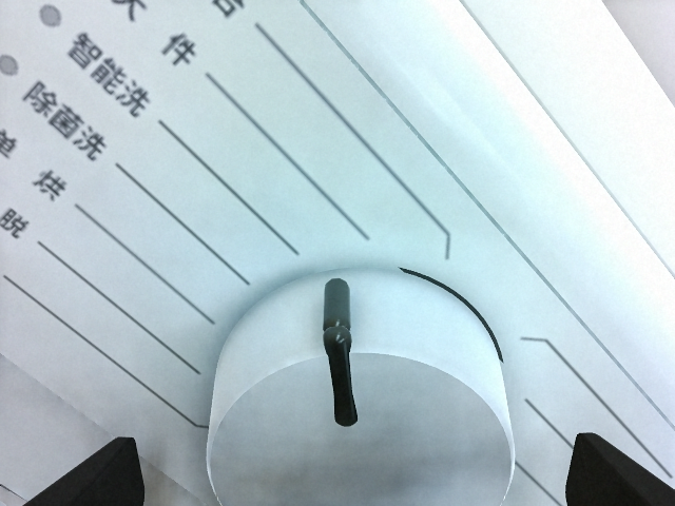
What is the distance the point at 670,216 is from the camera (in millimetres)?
188

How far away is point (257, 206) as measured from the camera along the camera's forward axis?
109 mm

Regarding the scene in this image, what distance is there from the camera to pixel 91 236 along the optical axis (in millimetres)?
111

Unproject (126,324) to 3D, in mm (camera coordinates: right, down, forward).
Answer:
(-39, 13, 120)

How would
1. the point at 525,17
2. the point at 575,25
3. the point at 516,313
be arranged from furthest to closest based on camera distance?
the point at 575,25, the point at 525,17, the point at 516,313

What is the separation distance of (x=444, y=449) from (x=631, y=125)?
0.169 meters

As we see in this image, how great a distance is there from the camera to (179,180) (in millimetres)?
107

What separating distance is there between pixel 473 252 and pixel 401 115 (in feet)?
0.089

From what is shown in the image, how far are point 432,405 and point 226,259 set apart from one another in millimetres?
43

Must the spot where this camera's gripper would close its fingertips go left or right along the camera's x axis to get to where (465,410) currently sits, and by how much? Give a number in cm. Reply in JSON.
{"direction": "right", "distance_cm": 1.7}

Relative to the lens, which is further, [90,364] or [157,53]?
[90,364]

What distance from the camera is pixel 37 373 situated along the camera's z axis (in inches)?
4.98

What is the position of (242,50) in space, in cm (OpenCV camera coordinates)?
(-1.4, -3.0, 9.8)

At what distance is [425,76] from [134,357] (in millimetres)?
74

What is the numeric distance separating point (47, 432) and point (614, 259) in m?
0.119

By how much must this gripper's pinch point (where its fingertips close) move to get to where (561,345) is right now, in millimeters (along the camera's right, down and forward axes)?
(39, -19, 10)

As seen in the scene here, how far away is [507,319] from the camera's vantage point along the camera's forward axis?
0.389 feet

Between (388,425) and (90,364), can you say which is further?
(90,364)

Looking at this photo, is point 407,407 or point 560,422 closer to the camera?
point 407,407

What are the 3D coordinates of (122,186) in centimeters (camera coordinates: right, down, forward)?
(-3.5, -1.1, 10.7)

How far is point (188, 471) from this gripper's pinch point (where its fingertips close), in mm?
44

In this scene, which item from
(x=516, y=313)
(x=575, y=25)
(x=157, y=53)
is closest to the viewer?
(x=157, y=53)

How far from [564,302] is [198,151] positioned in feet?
0.229

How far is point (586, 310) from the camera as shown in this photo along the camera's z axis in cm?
11.9

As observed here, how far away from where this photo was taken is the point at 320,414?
100 mm

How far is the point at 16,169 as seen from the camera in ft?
0.348
